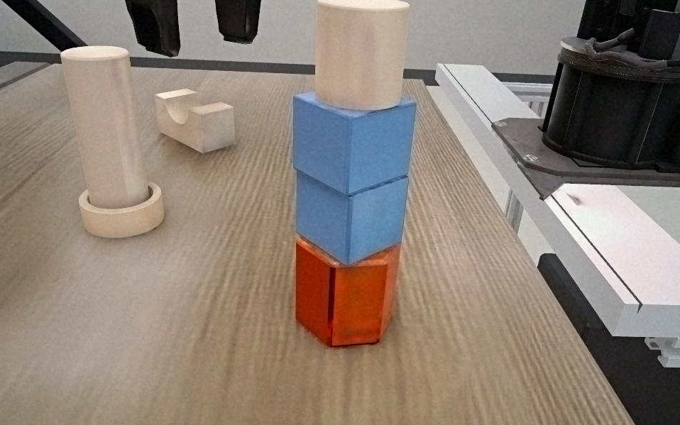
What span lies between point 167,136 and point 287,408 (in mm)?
280

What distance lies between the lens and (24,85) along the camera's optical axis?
50.5 centimetres

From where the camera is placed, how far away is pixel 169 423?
17.4 cm

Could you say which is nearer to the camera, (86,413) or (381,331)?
(86,413)

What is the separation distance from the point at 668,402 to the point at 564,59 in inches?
20.97

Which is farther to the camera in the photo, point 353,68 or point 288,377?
point 288,377

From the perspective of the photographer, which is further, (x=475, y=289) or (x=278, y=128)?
(x=278, y=128)

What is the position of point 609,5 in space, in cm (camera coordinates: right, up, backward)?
(19.7, 15.2, -38.7)

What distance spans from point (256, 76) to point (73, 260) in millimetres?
368

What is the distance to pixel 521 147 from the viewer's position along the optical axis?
0.41 metres

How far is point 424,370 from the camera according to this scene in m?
0.20

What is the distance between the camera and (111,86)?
245mm

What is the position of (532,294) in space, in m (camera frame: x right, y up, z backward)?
(0.090, -0.038, -0.247)

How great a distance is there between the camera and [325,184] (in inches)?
7.04

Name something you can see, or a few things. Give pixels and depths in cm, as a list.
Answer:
- tall cream cylinder [116, 177]: 26.5 cm
- cream arch [179, 109]: 39.9 cm
- red hexagonal block [353, 311]: 20.1 cm

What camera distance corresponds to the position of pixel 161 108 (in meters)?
0.40

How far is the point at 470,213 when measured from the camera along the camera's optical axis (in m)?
0.32

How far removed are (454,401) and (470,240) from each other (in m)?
0.12
